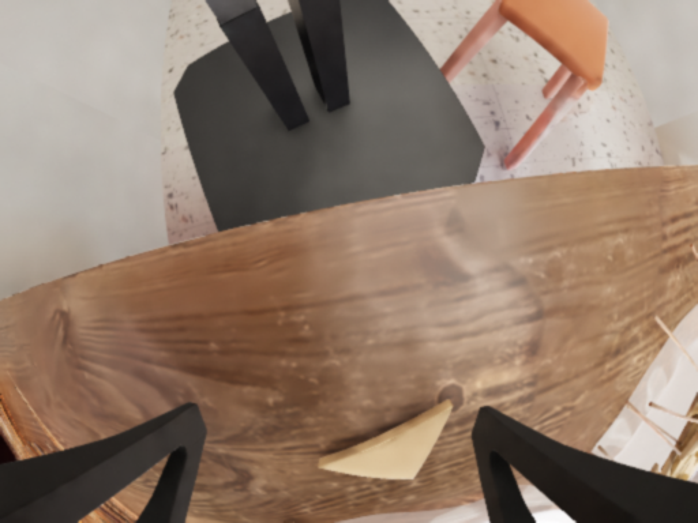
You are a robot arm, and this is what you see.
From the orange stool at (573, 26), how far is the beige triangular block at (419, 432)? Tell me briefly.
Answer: roughly 75.0 cm
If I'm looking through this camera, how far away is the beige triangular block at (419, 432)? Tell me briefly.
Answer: I'd say 10.7 cm.
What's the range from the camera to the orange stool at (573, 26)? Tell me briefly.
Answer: The camera is 35.8 cm from the orange stool at (573, 26).
